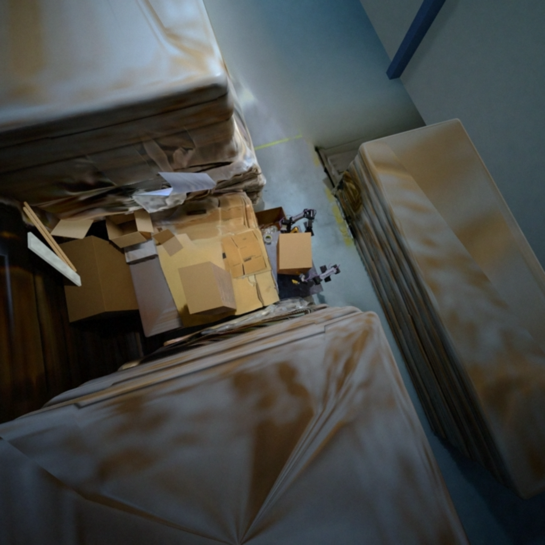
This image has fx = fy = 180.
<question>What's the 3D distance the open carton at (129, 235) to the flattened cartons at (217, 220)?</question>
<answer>approx. 0.88m</answer>
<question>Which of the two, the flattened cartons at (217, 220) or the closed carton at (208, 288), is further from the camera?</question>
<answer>the flattened cartons</answer>
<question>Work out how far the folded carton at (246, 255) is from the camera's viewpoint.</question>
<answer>approx. 2.00m</answer>
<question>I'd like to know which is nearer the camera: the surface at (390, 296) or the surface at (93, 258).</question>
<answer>the surface at (93, 258)</answer>
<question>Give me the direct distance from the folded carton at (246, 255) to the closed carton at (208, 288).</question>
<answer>approx. 0.71m</answer>
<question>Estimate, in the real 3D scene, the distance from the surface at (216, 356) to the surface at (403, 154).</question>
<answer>approx. 3.01m</answer>
